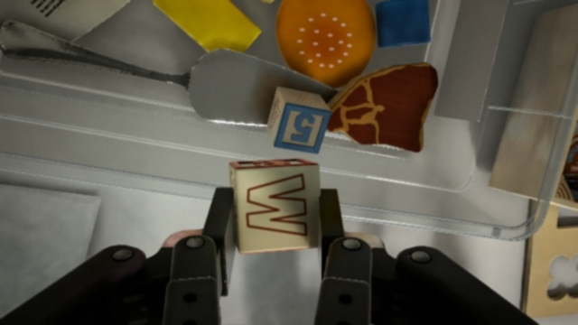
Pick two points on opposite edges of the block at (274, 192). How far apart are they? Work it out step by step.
Real span: about 3.3 cm
Opposite edges: (273, 159), (278, 250)
Apparent span = sqrt((278 - 273)^2 + (250 - 159)^2) = 91 px
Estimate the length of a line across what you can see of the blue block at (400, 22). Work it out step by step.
Real span: about 3.4 cm
Opposite edges: (376, 24), (429, 21)
Apparent span = sqrt((429 - 376)^2 + (24 - 21)^2) = 53 px
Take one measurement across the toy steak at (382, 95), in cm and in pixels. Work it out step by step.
Real span: about 5.3 cm
Opposite edges: (375, 144), (387, 65)
Apparent span = sqrt((387 - 375)^2 + (144 - 65)^2) = 80 px
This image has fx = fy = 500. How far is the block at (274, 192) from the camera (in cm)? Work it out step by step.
Distance = focal length * real span / apparent span = 500 * 3.3 / 91 = 18.1 cm
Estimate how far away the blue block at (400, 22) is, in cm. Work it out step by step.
Distance = focal length * real span / apparent span = 500 * 3.4 / 53 = 32.1 cm
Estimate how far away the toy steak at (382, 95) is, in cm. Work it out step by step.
Distance = focal length * real span / apparent span = 500 * 5.3 / 80 = 33.1 cm
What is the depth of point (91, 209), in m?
0.318
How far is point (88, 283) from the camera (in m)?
0.123
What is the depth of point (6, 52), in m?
0.288
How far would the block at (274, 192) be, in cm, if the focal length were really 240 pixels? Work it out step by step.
Distance = focal length * real span / apparent span = 240 * 3.3 / 91 = 8.7 cm
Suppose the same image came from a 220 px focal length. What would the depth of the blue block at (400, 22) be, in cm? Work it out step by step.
Distance = focal length * real span / apparent span = 220 * 3.4 / 53 = 14.1 cm
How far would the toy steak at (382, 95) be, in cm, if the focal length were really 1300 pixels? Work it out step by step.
Distance = focal length * real span / apparent span = 1300 * 5.3 / 80 = 86.1 cm
